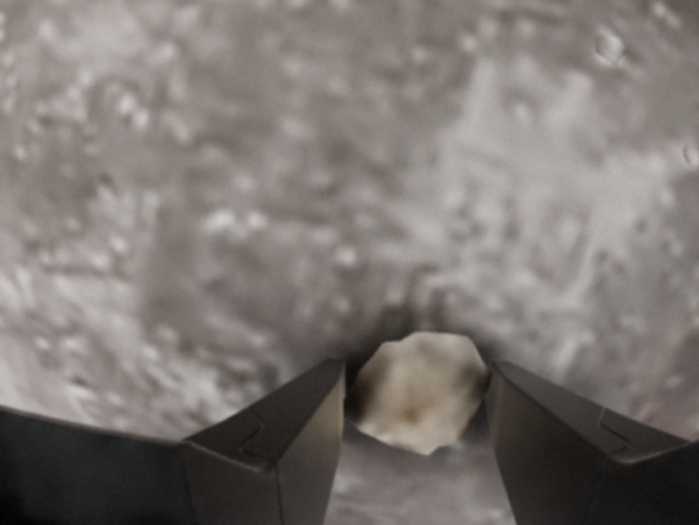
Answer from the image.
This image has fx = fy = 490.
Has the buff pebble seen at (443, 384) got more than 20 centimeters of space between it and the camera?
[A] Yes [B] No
[B] No
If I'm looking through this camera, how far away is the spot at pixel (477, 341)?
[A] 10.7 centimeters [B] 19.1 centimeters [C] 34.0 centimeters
[A] 10.7 centimeters
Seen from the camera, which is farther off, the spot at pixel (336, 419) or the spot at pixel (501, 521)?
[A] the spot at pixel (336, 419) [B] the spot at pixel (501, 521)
[B] the spot at pixel (501, 521)
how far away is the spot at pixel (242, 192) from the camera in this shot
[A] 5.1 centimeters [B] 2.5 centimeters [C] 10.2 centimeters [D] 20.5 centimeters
[C] 10.2 centimeters
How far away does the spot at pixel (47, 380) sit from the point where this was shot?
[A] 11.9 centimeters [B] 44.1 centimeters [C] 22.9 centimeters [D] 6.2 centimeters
[A] 11.9 centimeters
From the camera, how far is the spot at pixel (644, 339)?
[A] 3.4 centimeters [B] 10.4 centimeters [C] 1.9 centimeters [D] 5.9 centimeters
[B] 10.4 centimeters
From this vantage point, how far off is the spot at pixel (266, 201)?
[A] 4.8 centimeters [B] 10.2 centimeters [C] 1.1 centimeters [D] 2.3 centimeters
[B] 10.2 centimeters
